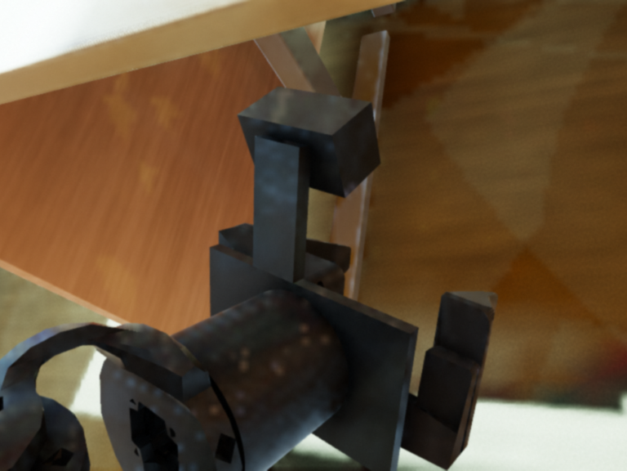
(1) Out of the point at [11, 94] and the point at [332, 411], which one is the farther away? Tell me briefly.
Solution: The point at [11, 94] lies farther out.
(2) Judge whether the point at [236, 3] lies more than 40 cm away from the camera. Answer yes or no.
Solution: no
(3) Tell me: the point at [429, 60] or the point at [7, 424], which is nearer the camera? Tell me briefly.
Solution: I'd say the point at [7, 424].
(4) How far does the camera sit from the point at [523, 438]? A rough figure will do. Tell me briefly.
Solution: About 77 cm from the camera.
(5) Please report the distance between the lens and the point at [173, 413]. A rough figure will do. Tell me briefly.
Solution: Looks like 15 cm.
(6) Length of the straight line joining the point at [523, 438] and the point at [429, 60]? A rough figure will do. Tell me briefly.
Solution: The distance is about 87 cm.
(7) What's the as-the-crow-flies distance from the point at [7, 424] to the point at [332, 411]? A rough figure will do. Tell me briefly.
Solution: About 11 cm.
